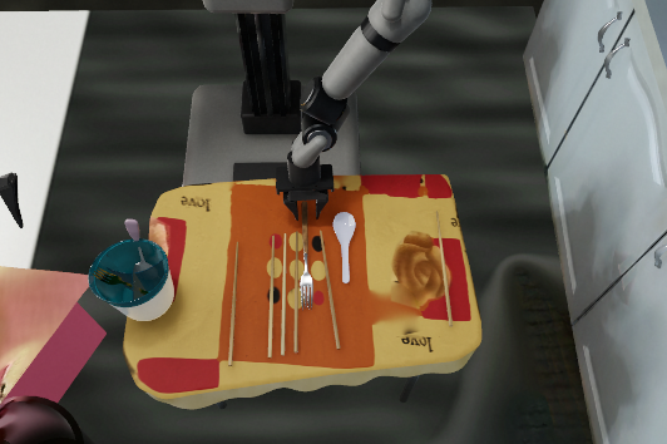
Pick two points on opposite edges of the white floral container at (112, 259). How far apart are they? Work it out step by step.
True size ≈ 14.4 cm
Edges: (100, 253), (172, 299)
Size in pixels = √((172 − 100)² + (299 − 253)²) = 85 px
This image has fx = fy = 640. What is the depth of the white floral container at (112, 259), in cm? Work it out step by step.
Distance from the camera = focal length × true size / size in pixels = 640 × 14.4 / 85 = 108.4 cm
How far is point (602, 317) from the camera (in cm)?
144.9
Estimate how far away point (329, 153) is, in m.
1.75
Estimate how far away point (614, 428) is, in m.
1.38
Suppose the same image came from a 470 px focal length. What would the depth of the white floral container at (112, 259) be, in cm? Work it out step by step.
Distance from the camera = focal length × true size / size in pixels = 470 × 14.4 / 85 = 79.6 cm
